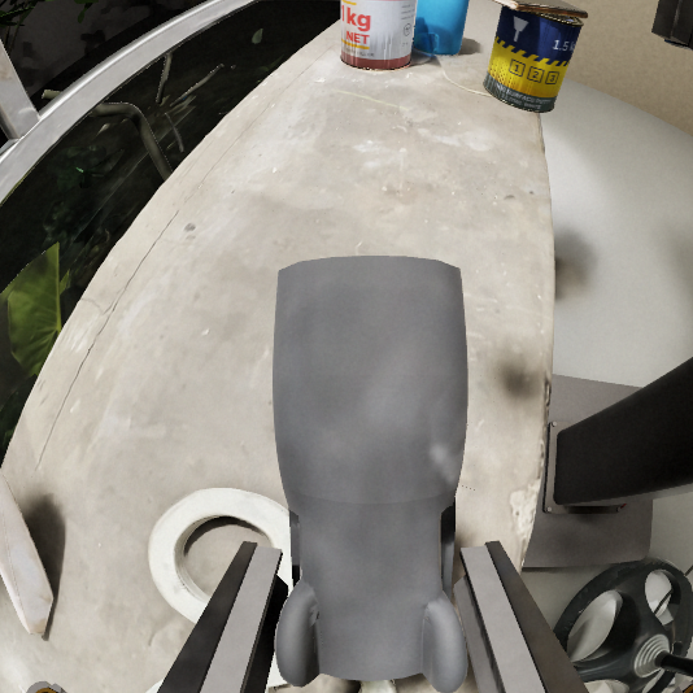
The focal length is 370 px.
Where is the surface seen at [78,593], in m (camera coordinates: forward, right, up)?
(0.176, -0.188, -0.179)

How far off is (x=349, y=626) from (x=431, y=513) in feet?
0.121

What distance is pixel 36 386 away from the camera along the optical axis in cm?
23.9

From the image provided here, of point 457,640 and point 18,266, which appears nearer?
point 457,640

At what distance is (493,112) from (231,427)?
1.490 ft

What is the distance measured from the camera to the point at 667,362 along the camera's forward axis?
789mm

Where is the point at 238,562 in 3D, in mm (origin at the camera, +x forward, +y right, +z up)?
(89, -30, -60)

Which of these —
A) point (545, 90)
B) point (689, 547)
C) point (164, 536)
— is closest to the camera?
point (164, 536)

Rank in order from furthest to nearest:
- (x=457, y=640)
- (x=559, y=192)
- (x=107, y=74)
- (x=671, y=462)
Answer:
(x=559, y=192), (x=671, y=462), (x=107, y=74), (x=457, y=640)

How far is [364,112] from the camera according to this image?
37.1 centimetres

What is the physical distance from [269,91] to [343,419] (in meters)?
0.481

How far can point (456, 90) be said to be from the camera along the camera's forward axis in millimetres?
400

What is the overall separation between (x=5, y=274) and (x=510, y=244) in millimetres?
1944

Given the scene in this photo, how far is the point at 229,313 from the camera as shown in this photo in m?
0.264

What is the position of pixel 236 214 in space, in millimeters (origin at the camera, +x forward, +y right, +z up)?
(305, -98, 113)

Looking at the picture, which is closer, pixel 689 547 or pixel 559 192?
pixel 689 547

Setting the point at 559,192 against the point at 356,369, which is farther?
the point at 559,192

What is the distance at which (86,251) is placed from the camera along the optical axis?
121.9 cm

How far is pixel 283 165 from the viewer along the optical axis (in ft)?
1.086

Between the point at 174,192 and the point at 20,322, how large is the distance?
0.357m

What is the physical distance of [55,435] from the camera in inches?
8.79

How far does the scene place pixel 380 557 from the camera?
0.077 meters

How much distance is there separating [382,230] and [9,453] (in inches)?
14.60
